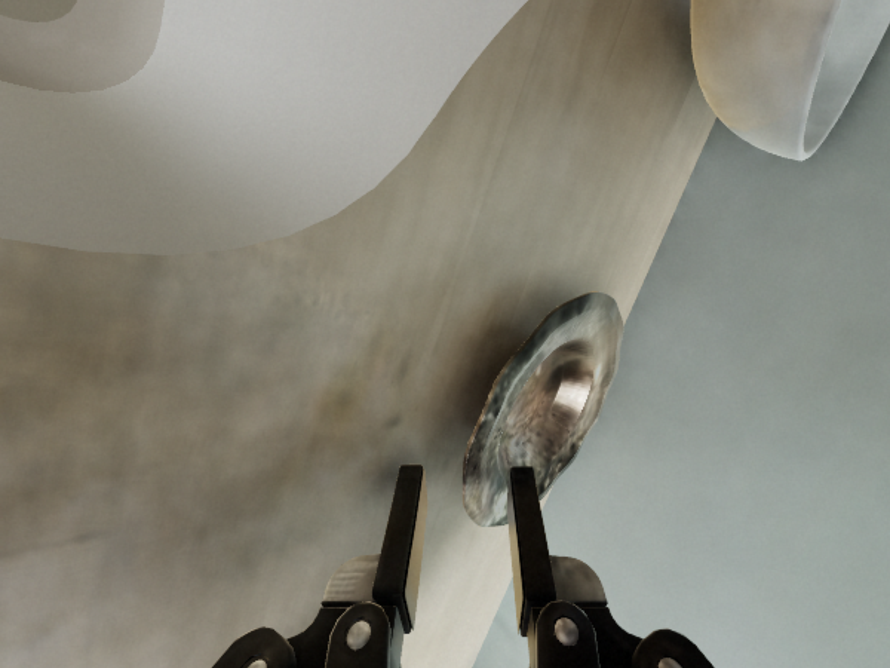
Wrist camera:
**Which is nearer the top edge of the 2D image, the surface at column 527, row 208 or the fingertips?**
the surface at column 527, row 208

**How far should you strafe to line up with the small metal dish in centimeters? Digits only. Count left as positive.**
-2.3

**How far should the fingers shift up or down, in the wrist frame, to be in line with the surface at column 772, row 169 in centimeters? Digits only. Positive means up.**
8.4

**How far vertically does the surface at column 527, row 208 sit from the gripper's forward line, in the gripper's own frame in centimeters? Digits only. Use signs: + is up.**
7.9

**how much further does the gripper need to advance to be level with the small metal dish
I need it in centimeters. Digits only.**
4.3

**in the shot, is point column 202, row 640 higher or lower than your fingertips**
lower

